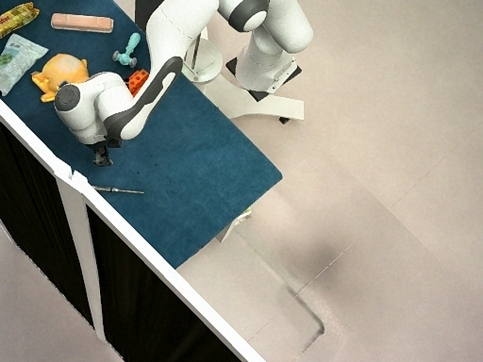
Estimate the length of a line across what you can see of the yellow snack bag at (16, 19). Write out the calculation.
Real span ≈ 6.4 cm
Endpoints: (11, 9), (20, 26)
Span in the image = √((20 − 11)² + (26 − 9)²) = 19 px
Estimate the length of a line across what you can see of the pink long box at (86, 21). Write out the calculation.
Real span ≈ 19.2 cm
Endpoints: (51, 19), (112, 24)
Span in the image = √((112 − 51)² + (24 − 19)²) = 61 px
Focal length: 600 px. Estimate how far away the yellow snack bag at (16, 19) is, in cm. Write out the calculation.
Depth = focal length × real span / span in the image = 600 × 6.4 / 19 = 202.1 cm
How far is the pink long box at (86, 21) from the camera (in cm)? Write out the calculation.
Depth = focal length × real span / span in the image = 600 × 19.2 / 61 = 188.9 cm
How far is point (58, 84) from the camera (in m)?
1.838
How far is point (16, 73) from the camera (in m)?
1.879
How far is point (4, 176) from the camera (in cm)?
115.3
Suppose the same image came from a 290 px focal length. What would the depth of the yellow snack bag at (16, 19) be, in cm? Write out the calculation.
Depth = focal length × real span / span in the image = 290 × 6.4 / 19 = 97.7 cm
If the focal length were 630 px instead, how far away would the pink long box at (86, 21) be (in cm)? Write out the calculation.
Depth = focal length × real span / span in the image = 630 × 19.2 / 61 = 198.3 cm
